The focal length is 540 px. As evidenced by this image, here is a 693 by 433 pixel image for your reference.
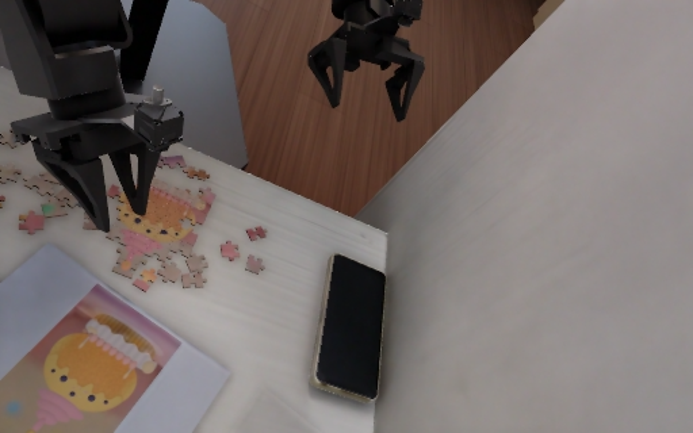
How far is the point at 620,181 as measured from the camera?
0.397m

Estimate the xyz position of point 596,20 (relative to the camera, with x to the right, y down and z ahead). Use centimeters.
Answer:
(23.2, -18.2, 50.3)

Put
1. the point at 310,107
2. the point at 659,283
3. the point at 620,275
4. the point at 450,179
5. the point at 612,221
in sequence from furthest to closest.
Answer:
the point at 310,107, the point at 450,179, the point at 612,221, the point at 620,275, the point at 659,283

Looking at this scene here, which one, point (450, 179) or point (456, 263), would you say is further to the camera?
point (450, 179)

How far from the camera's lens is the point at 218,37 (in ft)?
4.813

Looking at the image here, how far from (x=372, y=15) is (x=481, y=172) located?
0.271 m

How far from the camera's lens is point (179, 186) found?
60.9 centimetres

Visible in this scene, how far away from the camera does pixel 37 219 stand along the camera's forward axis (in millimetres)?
508

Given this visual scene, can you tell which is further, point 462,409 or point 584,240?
point 462,409

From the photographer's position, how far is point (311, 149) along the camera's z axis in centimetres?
178.9

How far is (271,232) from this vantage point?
2.091 feet

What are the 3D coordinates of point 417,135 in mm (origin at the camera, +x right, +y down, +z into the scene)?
(279, -316, 2125)

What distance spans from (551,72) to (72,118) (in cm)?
43.4

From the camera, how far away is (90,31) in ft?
1.324

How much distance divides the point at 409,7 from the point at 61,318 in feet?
1.619

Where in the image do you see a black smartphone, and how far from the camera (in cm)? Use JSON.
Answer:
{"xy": [343, 371], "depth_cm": 56.9}

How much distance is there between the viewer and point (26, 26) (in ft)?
1.209

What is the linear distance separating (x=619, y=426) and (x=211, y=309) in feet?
1.236
